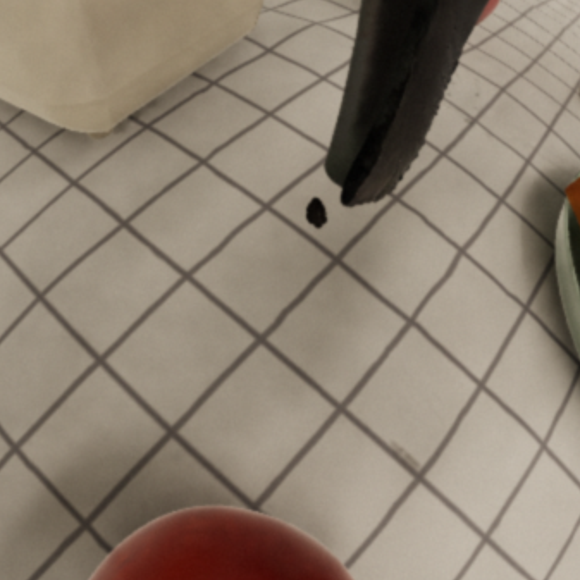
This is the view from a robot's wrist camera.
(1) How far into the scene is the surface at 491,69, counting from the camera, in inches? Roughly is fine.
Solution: Approximately 10in.
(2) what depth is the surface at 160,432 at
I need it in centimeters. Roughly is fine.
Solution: Approximately 14cm.
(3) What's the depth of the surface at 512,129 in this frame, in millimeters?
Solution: Approximately 239mm.
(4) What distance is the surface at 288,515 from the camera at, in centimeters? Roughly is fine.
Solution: Approximately 13cm.
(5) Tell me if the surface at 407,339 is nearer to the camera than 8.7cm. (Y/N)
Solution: N.
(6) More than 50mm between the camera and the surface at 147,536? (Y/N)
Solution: Y.
